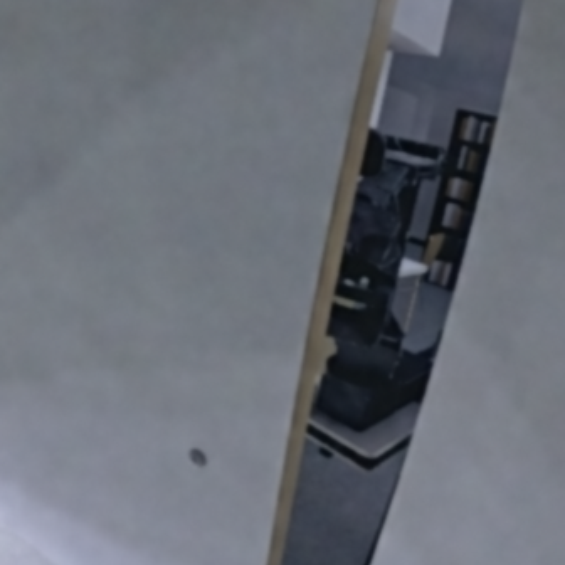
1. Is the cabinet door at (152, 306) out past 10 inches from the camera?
No.
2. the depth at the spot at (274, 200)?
6.6 inches.
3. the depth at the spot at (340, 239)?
6.8 inches.
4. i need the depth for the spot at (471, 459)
5.4 inches.
